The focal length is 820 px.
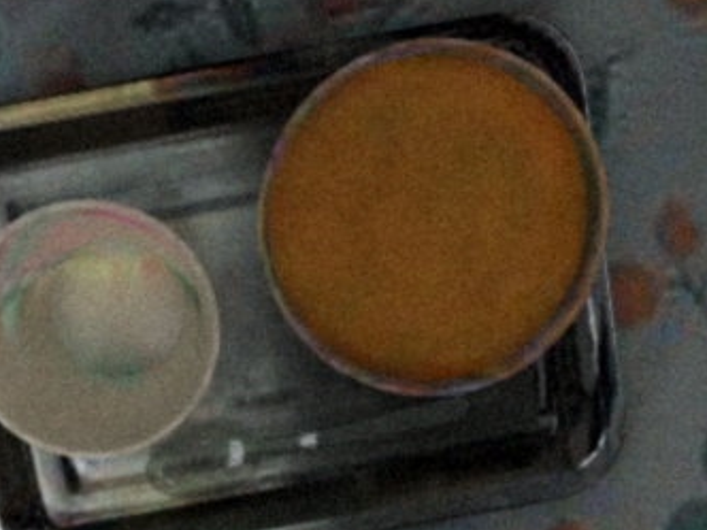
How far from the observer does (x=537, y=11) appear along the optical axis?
34.0 centimetres

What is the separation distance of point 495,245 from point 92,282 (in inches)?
5.86

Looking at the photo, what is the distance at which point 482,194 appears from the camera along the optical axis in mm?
290

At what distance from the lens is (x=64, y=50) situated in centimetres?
30.8

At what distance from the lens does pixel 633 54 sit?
347mm

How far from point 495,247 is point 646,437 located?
0.124 metres

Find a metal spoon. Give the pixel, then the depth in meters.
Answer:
(218, 473), 0.320 meters

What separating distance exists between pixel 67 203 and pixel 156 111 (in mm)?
83

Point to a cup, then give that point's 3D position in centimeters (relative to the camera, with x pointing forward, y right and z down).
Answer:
(60,335), at (30.4, -11.4, 2.7)

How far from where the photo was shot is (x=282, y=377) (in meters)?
0.326

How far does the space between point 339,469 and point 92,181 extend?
15.2 cm

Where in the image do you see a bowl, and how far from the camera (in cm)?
[541,343], 29.0 cm

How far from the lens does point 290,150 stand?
0.279 meters

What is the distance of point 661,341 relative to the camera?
0.355 metres

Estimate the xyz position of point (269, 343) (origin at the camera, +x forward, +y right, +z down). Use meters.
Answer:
(0.325, -0.035, 0.032)

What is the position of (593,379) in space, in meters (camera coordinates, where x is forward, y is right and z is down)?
(0.334, 0.092, 0.046)

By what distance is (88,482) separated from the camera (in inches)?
12.32
